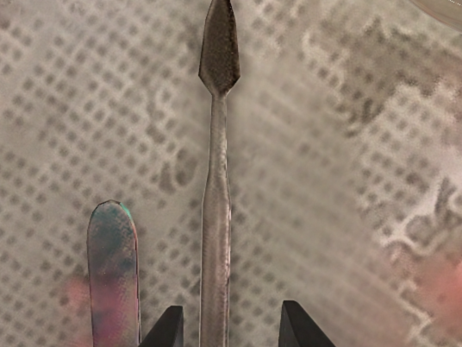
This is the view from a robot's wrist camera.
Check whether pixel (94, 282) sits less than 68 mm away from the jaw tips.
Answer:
Yep
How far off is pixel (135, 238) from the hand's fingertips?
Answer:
My estimate: 29 mm.
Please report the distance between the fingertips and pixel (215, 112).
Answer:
47 mm.
